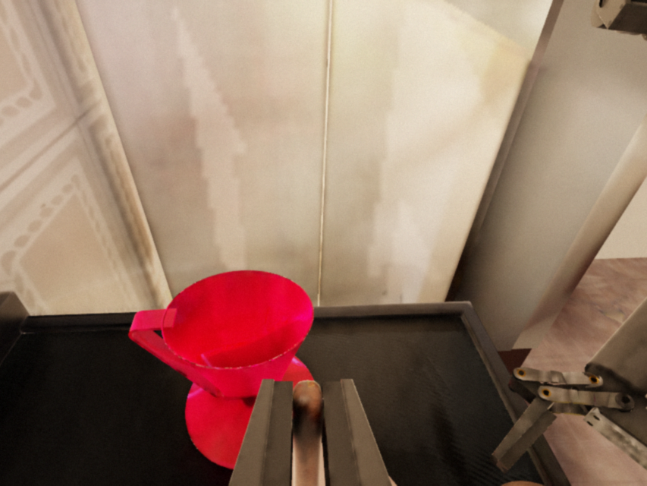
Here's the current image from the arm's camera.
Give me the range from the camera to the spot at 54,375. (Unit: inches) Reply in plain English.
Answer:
The z-distance from the camera to the spot at 54,375 is 14.7in.
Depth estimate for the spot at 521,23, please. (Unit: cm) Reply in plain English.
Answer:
Relative to the camera, the spot at 521,23 sits at a depth of 61.7cm.
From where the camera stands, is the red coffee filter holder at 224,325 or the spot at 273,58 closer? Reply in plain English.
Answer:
Between the red coffee filter holder at 224,325 and the spot at 273,58, the lens is nearest to the red coffee filter holder at 224,325.
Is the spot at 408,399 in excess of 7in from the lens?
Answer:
Yes
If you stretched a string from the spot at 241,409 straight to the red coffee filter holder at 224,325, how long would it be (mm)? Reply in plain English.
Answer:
The direct distance between the spot at 241,409 and the red coffee filter holder at 224,325 works out to 82mm.
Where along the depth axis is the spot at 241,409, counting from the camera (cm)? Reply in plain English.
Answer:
The spot at 241,409 has a depth from the camera of 34.1cm.
